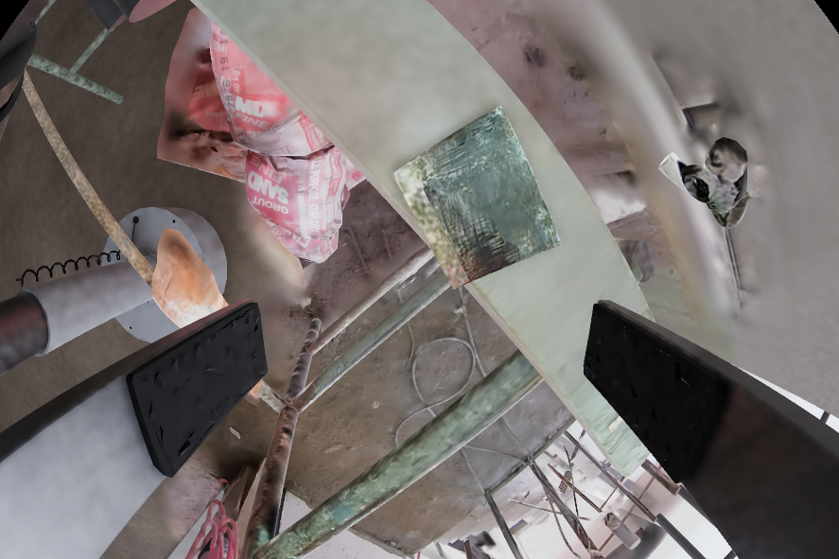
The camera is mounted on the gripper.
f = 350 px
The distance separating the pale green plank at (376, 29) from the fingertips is 0.206m.
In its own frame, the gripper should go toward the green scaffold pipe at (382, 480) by 0.043m left and 0.213m down.
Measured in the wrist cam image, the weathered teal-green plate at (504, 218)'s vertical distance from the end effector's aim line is 0.033m up.
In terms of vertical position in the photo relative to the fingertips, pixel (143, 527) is further down.
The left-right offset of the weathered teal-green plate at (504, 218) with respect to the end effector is 0.050m right.
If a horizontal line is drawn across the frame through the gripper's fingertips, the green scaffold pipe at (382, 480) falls below it.
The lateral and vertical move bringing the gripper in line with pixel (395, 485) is 0.030m left and 0.218m down.
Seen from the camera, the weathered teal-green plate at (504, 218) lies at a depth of 0.216m.
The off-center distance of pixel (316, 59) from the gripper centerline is 0.069m left.
